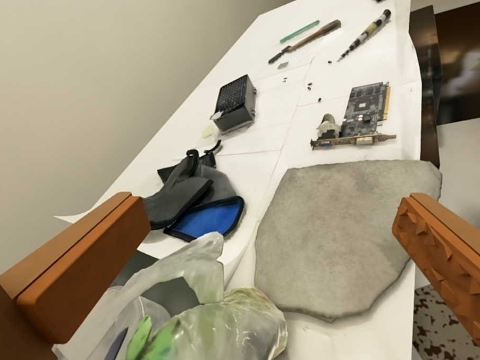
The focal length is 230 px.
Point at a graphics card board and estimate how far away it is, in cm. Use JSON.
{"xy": [356, 119], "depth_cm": 39.6}
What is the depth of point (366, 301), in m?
0.226
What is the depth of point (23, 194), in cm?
64.1
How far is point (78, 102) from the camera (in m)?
0.750
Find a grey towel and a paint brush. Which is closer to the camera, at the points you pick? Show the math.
Grey towel: pixel (351, 206), depth ≈ 28.6 cm
Paint brush: pixel (333, 23), depth ≈ 64.1 cm
Comparison: 28.6 < 64.1
Closer to the camera: grey towel
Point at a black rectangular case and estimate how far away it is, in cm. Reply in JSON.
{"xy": [240, 91], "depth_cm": 56.9}
